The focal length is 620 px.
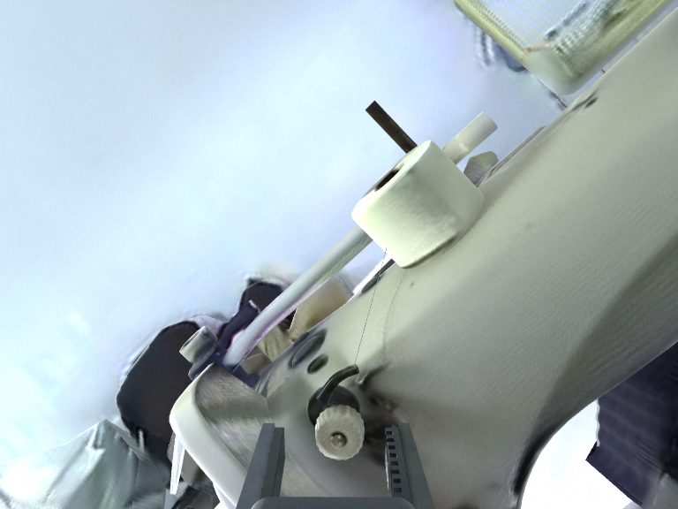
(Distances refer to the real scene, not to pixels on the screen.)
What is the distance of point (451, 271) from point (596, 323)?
0.166ft

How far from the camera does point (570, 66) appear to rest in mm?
248

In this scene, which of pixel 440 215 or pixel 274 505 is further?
pixel 440 215

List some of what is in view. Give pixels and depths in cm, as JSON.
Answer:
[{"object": "white cylinder", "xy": [430, 186], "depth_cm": 21.4}, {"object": "tension knob", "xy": [342, 426], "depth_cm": 18.9}]

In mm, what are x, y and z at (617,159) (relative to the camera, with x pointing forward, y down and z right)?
(196, -30, 89)

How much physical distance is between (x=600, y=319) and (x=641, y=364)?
0.029m

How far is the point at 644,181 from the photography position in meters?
0.194

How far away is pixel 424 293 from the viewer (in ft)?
0.698

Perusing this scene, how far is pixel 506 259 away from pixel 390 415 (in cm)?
6.6

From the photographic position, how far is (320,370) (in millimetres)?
222

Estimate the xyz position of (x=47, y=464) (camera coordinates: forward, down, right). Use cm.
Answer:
(84.4, 28.7, -40.0)

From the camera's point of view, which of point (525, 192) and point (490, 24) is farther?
point (490, 24)

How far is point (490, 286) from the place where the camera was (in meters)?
0.204

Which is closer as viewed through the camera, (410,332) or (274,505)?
(274,505)

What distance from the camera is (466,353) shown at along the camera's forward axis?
8.06 inches

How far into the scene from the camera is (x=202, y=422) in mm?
199

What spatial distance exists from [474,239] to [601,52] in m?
0.101

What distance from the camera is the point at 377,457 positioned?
21.4 centimetres
